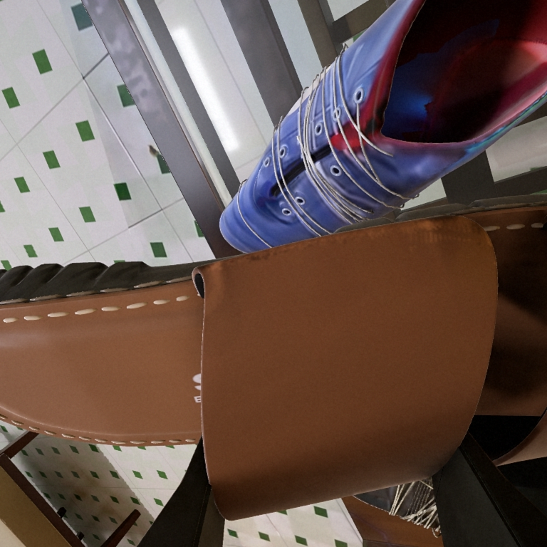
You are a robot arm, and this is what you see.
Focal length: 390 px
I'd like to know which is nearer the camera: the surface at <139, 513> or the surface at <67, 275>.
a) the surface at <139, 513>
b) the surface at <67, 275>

b) the surface at <67, 275>

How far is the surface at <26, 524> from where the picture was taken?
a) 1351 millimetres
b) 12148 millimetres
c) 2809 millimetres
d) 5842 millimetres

a) 1351 millimetres

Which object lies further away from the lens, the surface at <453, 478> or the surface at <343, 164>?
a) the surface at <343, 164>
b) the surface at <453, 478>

a) the surface at <343, 164>

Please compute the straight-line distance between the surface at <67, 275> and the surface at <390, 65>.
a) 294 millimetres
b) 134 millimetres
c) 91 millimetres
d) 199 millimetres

b) 134 millimetres

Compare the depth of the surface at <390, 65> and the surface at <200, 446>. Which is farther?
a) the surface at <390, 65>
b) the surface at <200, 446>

a) the surface at <390, 65>

